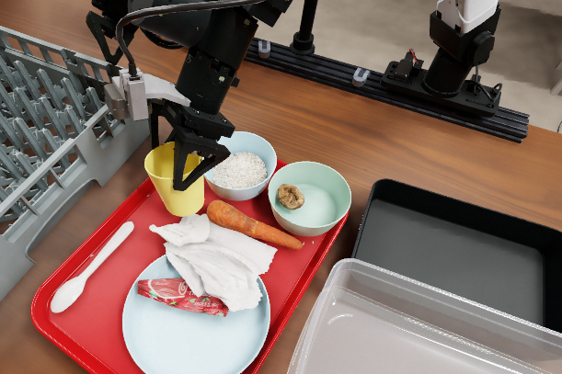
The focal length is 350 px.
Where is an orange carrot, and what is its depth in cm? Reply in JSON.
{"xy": [231, 214], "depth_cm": 51.0}
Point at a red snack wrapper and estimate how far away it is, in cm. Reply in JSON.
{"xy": [173, 297], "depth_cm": 46.3}
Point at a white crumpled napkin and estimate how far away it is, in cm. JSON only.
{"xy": [232, 268], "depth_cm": 47.0}
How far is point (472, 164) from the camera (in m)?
0.60
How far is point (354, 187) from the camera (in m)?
0.58
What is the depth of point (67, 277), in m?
0.49
